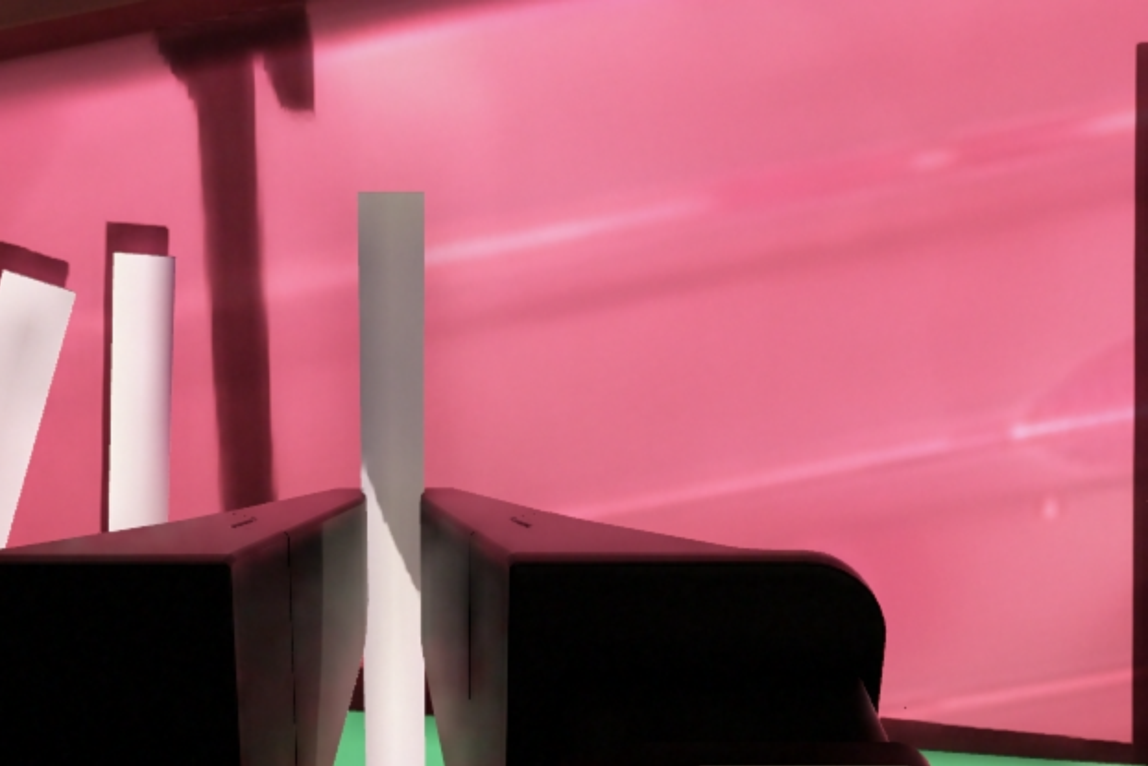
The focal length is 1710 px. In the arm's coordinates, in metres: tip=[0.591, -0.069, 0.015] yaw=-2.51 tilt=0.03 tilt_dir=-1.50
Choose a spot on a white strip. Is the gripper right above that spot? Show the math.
White strip: at (10, 408)
Spot straight below the gripper: (402, 435)
Offset right in the image: about -0.052 m
Offset up in the image: about 0.006 m
Image right, in the arm's axes = (cos(yaw), sin(yaw)) = (cos(-2.51), sin(-2.51)) = (-0.807, -0.590)
Image up, in the arm's axes = (-sin(yaw), cos(yaw)) = (0.590, -0.807)
Move = offset right * image right + offset up * image up = -0.052 * (-0.807, -0.590) + 0.006 * (0.590, -0.807) = (0.046, 0.026) m
New position = tip + move = (0.591, -0.069) + (0.046, 0.026) = (0.637, -0.043) m
Length of the move = sqrt(0.046^2 + 0.026^2) = 0.053 m
Lined up (within 0.02 m)? 0.053 >= 0.02, so no
